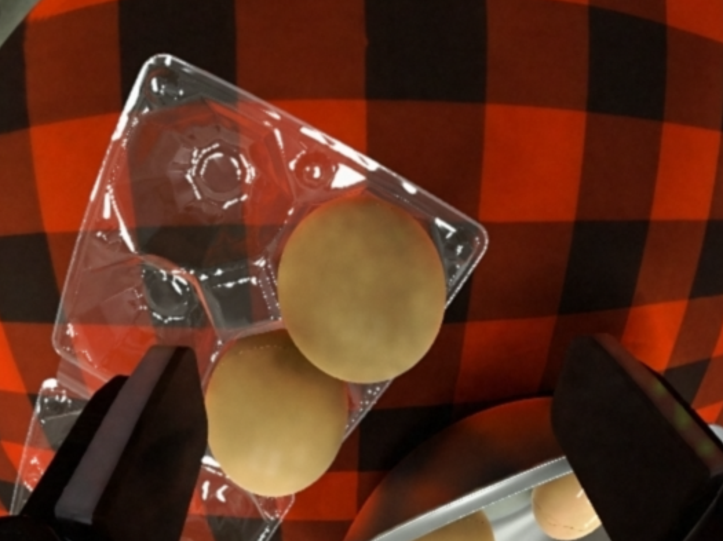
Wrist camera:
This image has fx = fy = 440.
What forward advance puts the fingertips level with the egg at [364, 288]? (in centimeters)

1.4 centimeters

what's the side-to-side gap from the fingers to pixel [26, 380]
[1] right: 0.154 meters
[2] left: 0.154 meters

2

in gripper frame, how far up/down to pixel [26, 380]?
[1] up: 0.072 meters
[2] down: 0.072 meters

2

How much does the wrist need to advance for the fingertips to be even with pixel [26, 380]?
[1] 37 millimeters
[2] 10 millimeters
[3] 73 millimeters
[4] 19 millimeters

3

